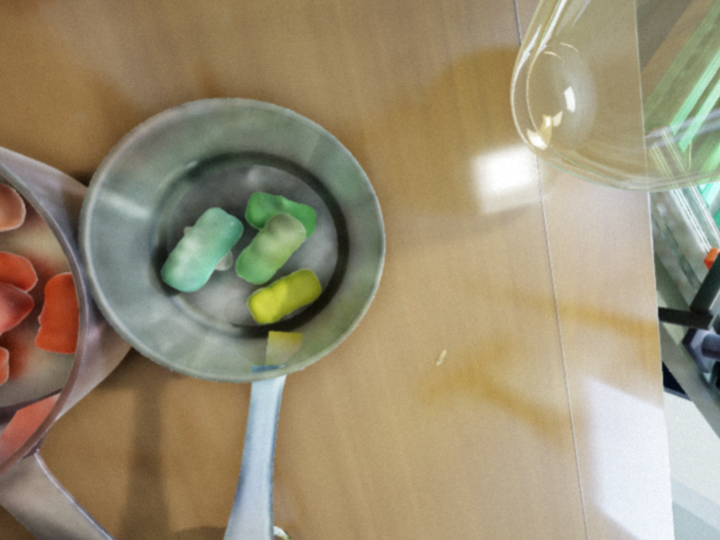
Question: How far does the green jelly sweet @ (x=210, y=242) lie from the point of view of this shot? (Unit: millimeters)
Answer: 71 mm.

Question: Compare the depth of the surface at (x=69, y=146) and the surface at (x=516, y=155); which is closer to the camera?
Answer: The surface at (x=69, y=146).

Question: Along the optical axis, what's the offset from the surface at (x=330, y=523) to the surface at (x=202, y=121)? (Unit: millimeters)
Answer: -45 mm.

